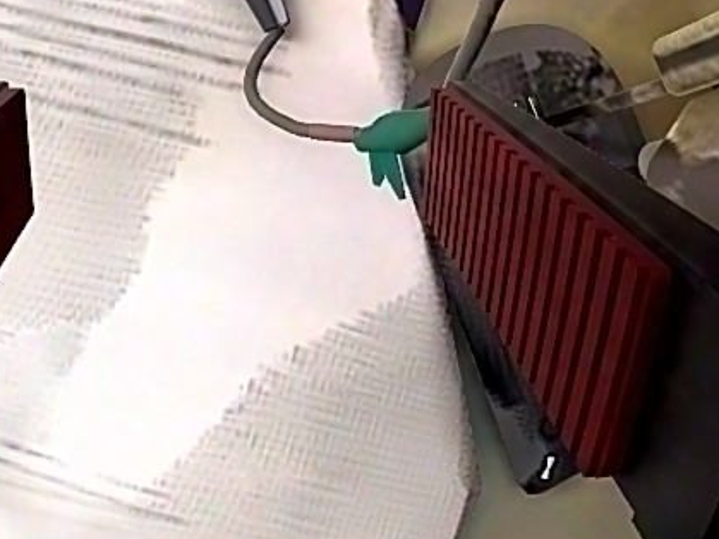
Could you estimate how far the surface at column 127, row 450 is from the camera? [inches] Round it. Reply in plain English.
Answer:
From the look of it, the surface at column 127, row 450 is 13 in from the camera.
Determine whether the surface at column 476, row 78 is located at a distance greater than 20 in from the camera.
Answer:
No.
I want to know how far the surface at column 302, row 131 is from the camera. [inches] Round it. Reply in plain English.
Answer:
Measured from the camera, the surface at column 302, row 131 is 12 in away.
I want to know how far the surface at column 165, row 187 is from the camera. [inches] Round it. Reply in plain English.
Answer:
The surface at column 165, row 187 appears at a camera distance of 13 in.
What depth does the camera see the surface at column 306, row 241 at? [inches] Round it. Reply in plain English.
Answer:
Looking through the camera, the surface at column 306, row 241 is about 14 in away.
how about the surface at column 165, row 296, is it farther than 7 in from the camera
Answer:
Yes.
